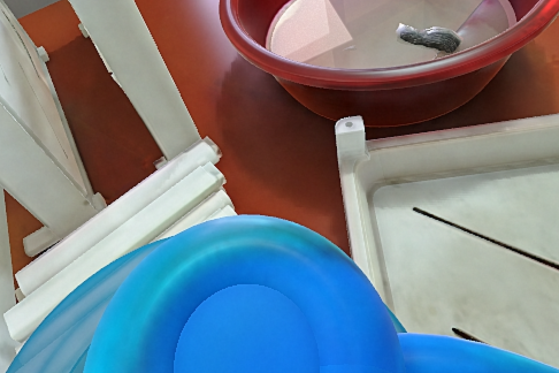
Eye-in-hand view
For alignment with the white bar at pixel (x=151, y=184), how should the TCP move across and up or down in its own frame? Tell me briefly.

Shift 111 millimetres to the left and 200 millimetres down.

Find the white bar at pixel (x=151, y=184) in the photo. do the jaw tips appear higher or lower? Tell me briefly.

The jaw tips are lower in the photo.

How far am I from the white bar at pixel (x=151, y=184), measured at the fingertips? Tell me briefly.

402 millimetres.

